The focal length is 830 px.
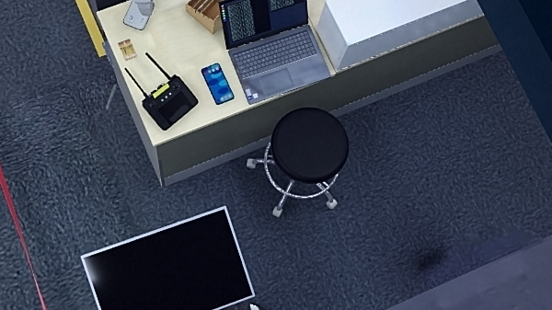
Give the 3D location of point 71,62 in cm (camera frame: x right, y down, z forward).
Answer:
(-100.1, -45.5, 403.5)

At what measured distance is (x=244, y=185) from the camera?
12.943ft

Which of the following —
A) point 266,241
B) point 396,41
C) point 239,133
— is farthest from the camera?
point 266,241

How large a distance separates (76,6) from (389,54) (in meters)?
1.637

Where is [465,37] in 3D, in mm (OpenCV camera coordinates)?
(854, -529, 3735)

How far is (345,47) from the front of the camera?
10.354ft

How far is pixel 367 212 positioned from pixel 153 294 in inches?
57.24

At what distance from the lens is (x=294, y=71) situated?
3333 mm

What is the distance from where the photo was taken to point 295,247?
3.884 metres

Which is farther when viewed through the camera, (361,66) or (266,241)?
(266,241)

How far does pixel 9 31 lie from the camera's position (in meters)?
4.048

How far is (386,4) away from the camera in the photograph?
125.42 inches

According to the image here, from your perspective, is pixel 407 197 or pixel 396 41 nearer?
pixel 396 41

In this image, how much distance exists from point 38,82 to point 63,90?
0.131 meters

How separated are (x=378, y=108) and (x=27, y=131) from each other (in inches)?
67.37

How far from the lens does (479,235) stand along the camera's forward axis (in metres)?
3.989

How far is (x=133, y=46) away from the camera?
3307 mm
